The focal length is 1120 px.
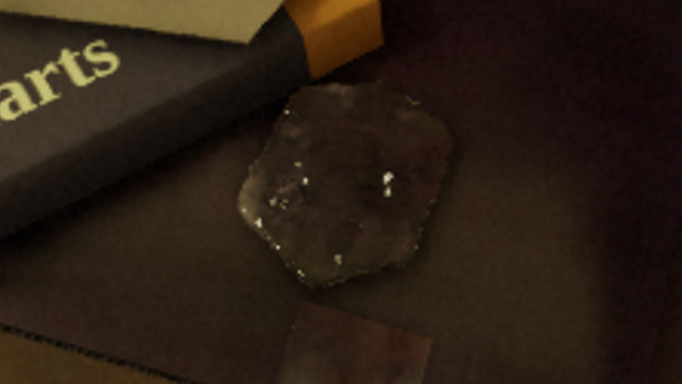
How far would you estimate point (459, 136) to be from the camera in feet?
1.187

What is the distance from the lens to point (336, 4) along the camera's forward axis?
1.128 feet

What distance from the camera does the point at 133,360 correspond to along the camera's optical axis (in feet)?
1.079

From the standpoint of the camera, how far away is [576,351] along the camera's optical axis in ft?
1.110

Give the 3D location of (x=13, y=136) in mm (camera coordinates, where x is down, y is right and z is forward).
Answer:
(-15, -88, 321)

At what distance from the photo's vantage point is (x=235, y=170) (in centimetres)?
35.2

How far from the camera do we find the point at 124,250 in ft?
1.118

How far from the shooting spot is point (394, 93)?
14.21 inches

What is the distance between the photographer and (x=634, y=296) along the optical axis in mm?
346

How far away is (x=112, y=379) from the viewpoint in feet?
1.073

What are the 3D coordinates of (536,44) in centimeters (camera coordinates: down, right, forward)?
(-5.0, 6.6, 37.7)
